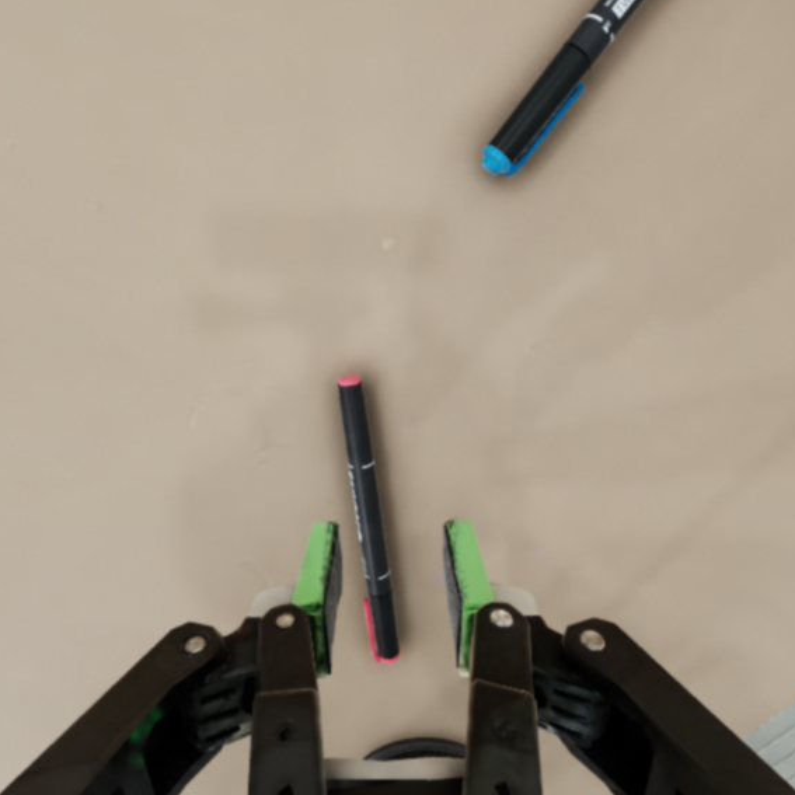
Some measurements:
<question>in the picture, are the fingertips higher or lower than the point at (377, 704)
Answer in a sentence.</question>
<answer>The fingertips are higher in the picture.</answer>
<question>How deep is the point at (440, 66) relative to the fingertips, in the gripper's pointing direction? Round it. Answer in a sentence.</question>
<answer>The along-axis distance from the fingertips to the point at (440, 66) works out to 0.04 m.</answer>
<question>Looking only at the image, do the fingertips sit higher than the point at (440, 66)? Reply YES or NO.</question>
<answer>NO.</answer>
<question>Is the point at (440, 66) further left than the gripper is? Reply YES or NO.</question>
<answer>NO</answer>
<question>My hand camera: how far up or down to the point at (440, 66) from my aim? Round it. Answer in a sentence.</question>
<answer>Measured in the wrist cam image, the point at (440, 66)'s vertical distance from the end effector's aim line is 0.15 m up.</answer>
